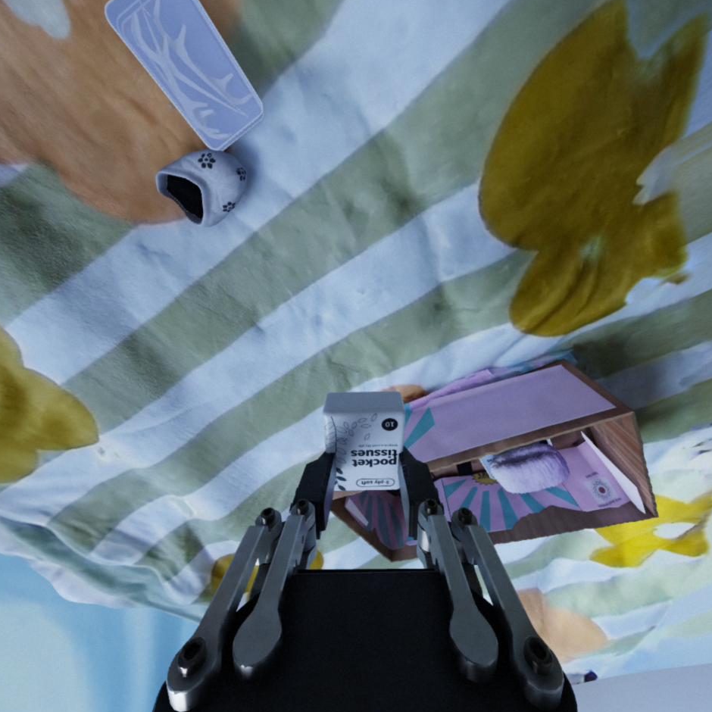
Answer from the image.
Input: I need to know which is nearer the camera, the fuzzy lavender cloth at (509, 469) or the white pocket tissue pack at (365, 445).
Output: white pocket tissue pack
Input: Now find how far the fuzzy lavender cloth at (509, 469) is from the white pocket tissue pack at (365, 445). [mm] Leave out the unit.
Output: 251
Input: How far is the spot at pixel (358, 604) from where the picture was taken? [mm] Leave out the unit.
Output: 78
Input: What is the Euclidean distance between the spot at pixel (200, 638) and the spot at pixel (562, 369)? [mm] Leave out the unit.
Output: 335
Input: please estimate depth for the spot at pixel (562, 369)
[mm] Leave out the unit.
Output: 272
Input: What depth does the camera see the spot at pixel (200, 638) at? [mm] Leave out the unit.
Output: 64
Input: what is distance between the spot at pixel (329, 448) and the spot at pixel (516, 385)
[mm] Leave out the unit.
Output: 237
